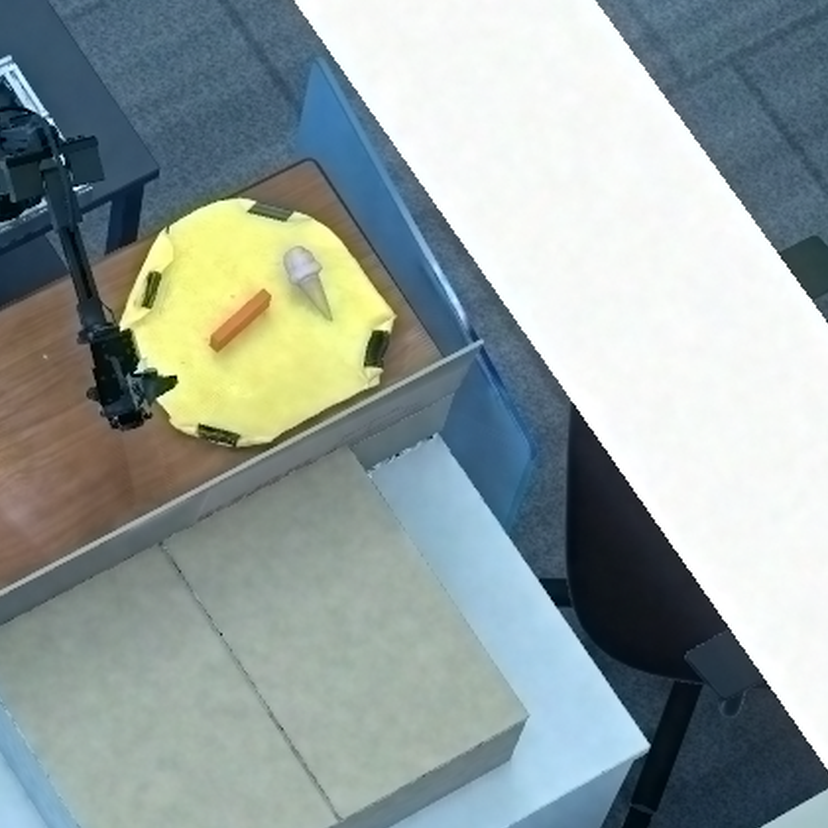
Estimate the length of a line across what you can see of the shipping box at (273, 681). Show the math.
Physical size ≈ 51.8 cm
Endpoints: (39, 812), (444, 587)
Size in pixels = √((444 − 39)² + (812 − 587)²) = 463 px
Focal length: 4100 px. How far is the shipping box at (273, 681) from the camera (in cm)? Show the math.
Distance = focal length × physical size / size in pixels = 4100 × 51.8 / 463 = 458.7 cm
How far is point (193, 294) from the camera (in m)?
4.723
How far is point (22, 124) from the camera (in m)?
4.667
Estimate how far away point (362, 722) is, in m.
4.517
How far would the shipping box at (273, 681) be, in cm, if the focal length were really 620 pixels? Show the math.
Distance = focal length × physical size / size in pixels = 620 × 51.8 / 463 = 69.4 cm
